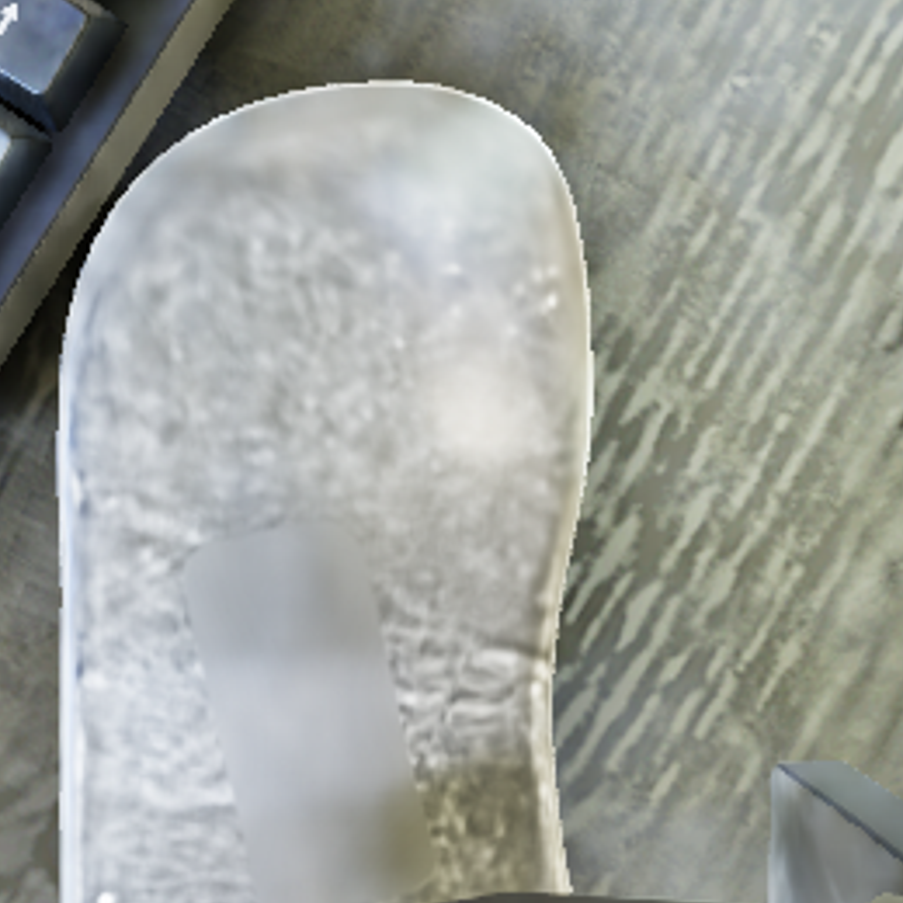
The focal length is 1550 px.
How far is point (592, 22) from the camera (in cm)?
23.5
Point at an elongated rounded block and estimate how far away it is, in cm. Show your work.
Location: (321, 738)
Edges: (59, 527), (575, 527)
Apparent size = 575 − 59 = 516 px
Real size ≈ 6.7 cm
Distance = focal length × real size ÷ apparent size = 1550 × 6.7 ÷ 516 = 20.1 cm
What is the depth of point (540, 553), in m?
0.200
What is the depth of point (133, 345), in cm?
19.8
